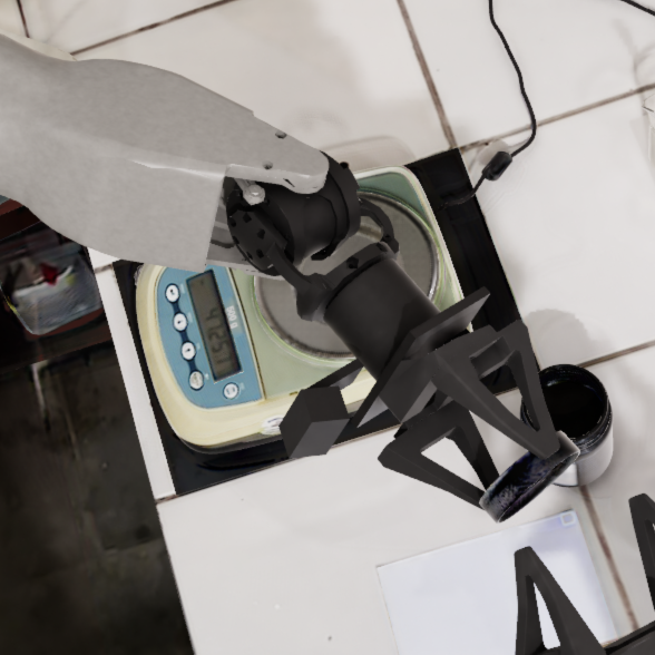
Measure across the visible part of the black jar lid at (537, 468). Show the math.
True size ≈ 6.5 cm
Endpoints: (486, 512), (571, 440)
Apparent size = sqrt((571 - 486)^2 + (512 - 440)^2) = 111 px
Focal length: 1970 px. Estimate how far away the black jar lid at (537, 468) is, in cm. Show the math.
Depth = focal length * true size / apparent size = 1970 * 6.5 / 111 = 115.4 cm
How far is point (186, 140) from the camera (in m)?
1.192
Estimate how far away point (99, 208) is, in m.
1.214
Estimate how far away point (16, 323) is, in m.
2.391
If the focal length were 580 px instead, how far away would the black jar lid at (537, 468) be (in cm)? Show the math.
Depth = focal length * true size / apparent size = 580 * 6.5 / 111 = 34.0 cm
